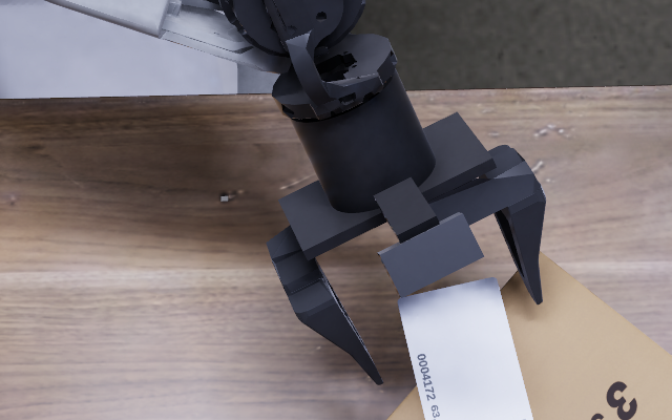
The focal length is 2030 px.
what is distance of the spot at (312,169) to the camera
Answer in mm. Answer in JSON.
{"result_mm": 1194}

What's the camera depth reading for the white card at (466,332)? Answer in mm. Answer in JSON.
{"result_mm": 1065}

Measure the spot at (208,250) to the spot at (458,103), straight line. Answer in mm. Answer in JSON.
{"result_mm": 172}

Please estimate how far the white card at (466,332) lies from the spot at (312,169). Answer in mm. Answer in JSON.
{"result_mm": 176}

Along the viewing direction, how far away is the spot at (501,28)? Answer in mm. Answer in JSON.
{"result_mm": 2165}

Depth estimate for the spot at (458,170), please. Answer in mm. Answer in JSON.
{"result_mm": 983}

